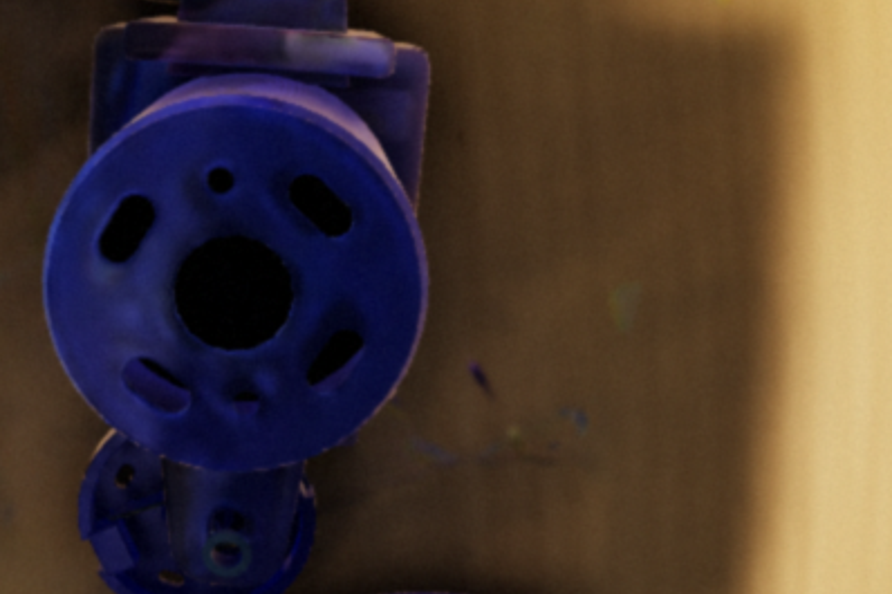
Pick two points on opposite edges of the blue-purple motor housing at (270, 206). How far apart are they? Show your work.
Actual size ≈ 2.6 cm
Edge pixels: (58, 204), (416, 208)
Size in the image = √((416 - 58)² + (208 - 204)²) = 358 px
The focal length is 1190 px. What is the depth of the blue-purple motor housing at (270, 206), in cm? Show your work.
Depth = focal length · actual size / size in the image = 1190 · 2.6 / 358 = 8.6 cm
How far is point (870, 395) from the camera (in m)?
0.139
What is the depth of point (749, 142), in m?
0.129
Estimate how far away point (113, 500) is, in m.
0.135
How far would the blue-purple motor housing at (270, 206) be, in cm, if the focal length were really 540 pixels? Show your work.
Depth = focal length · actual size / size in the image = 540 · 2.6 / 358 = 3.9 cm
